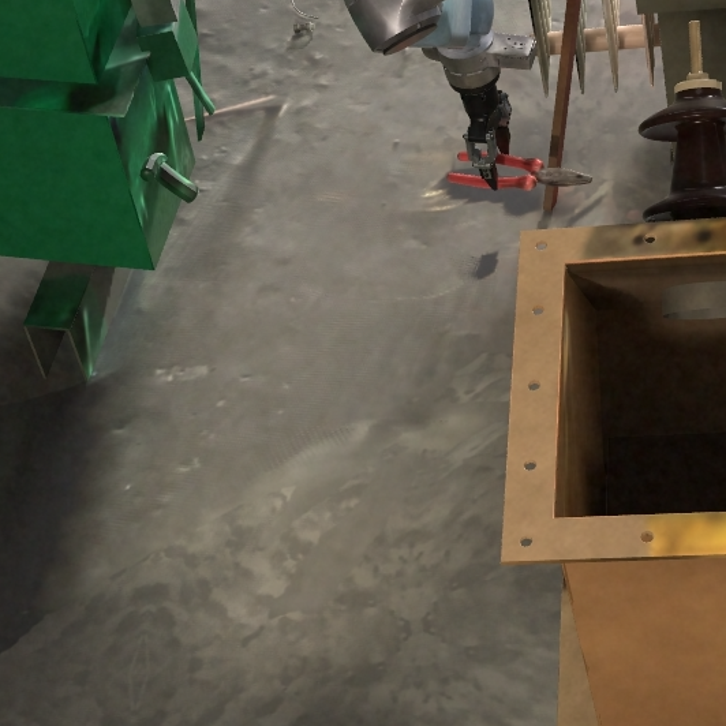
Which has the larger depth value, the surface at <595, 493> or the brown rod @ <567, 63>?
brown rod @ <567, 63>
Let me know the depth of the surface at <639, 472>. (Unit: m) No need to be exact. Number only.
2.1
Estimate how far from the lens the red handled pliers @ <577, 179> is. (Unit: m) No need to be exact. Number only.
2.9
Answer this for the image: the surface at <590, 419> closer to the camera than the surface at <486, 78>? (yes/no)
yes
What's the camera depth reading for the surface at <681, 431> in m? No need to be exact. Number only.
2.2
The surface at <657, 696> — depth in m? No need to be exact. Number only.
2.1
Find the distance between the surface at <643, 270> and the camera. (Unit: m) No need to be exact. Number only.
2.0
